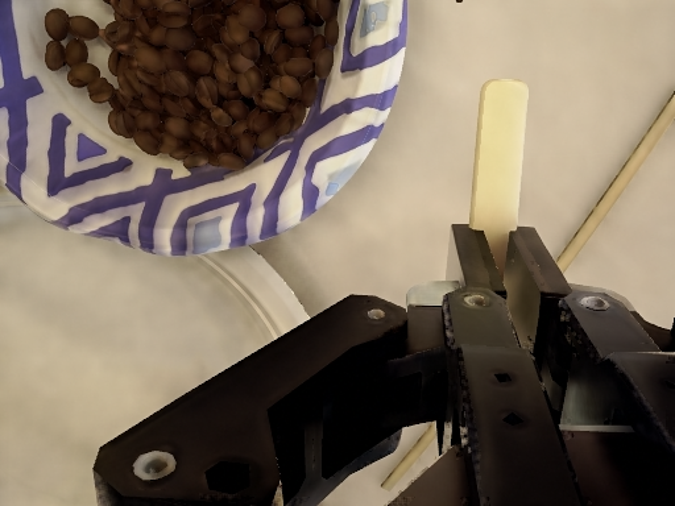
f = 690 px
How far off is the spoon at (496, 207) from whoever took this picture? 157mm.
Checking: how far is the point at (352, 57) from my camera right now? 210mm.
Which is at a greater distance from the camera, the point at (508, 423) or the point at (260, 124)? The point at (260, 124).
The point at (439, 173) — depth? 259mm.
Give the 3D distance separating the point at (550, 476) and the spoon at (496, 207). 88mm.
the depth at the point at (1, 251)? 282mm.
